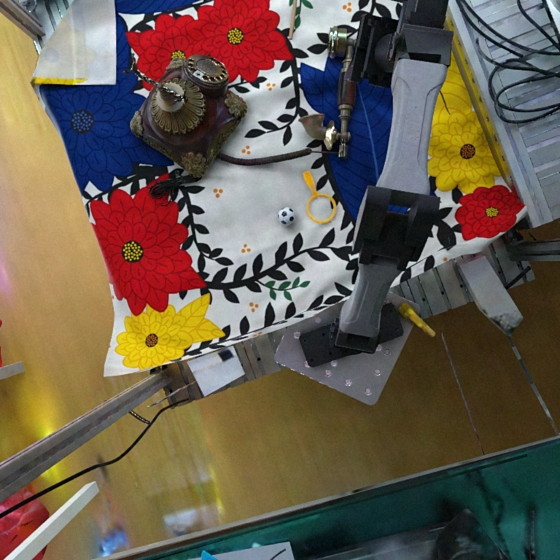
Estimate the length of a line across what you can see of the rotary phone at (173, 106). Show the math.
Physical size ≈ 21.2 cm
Endpoints: (147, 143), (210, 56)
Size in the image = √((210 - 147)² + (143 - 56)²) = 107 px
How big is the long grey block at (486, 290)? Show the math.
Physical size ≈ 17.0 cm
Endpoints: (467, 259), (512, 332)
Size in the image = √((512 - 467)² + (332 - 259)²) = 86 px
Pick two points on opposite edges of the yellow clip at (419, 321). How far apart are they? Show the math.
Physical size ≈ 8.6 cm
Endpoints: (401, 305), (434, 335)
Size in the image = √((434 - 401)² + (335 - 305)²) = 45 px
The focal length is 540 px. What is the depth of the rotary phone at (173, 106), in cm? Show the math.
Distance = focal length · physical size / size in the image = 540 · 21.2 / 107 = 107.0 cm
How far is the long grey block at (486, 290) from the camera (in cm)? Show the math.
Distance = focal length · physical size / size in the image = 540 · 17.0 / 86 = 106.7 cm
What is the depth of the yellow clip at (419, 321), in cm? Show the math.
Distance = focal length · physical size / size in the image = 540 · 8.6 / 45 = 103.2 cm
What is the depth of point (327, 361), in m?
1.063
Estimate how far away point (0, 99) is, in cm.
192.0
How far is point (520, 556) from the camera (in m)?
1.086
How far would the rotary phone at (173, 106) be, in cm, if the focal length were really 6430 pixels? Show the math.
Distance = focal length · physical size / size in the image = 6430 · 21.2 / 107 = 1274.0 cm
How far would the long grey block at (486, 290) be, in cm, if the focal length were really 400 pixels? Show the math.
Distance = focal length · physical size / size in the image = 400 · 17.0 / 86 = 79.1 cm
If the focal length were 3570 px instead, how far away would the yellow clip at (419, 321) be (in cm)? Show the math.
Distance = focal length · physical size / size in the image = 3570 · 8.6 / 45 = 682.3 cm
